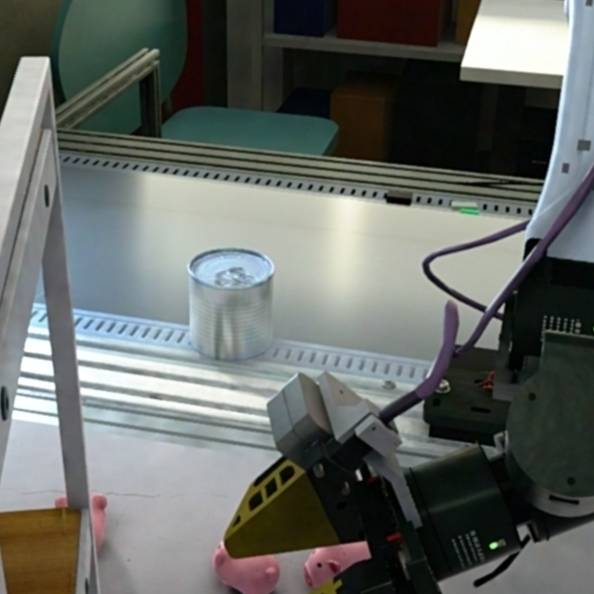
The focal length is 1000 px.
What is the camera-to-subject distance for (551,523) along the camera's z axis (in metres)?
0.479

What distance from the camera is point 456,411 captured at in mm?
778

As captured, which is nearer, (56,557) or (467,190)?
(56,557)

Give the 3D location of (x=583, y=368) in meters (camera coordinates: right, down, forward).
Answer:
(0.121, 0.030, 0.419)

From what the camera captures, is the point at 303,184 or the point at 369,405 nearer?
the point at 369,405

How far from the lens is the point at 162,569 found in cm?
65.4

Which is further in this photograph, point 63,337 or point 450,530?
point 450,530

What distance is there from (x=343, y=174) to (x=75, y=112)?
1.473 ft

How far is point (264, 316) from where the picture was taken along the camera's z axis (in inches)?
34.12

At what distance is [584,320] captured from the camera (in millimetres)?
497

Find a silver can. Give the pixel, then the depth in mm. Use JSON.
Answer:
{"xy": [238, 283], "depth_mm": 848}

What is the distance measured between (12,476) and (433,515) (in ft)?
1.233

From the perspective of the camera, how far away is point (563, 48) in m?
2.010

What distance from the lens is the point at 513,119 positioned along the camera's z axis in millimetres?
2215

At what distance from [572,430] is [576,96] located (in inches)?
7.27

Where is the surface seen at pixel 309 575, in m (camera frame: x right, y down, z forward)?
(0.008, 0.176, 0.630)

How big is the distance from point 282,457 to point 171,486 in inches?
8.14

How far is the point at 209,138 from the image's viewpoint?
2.370 meters
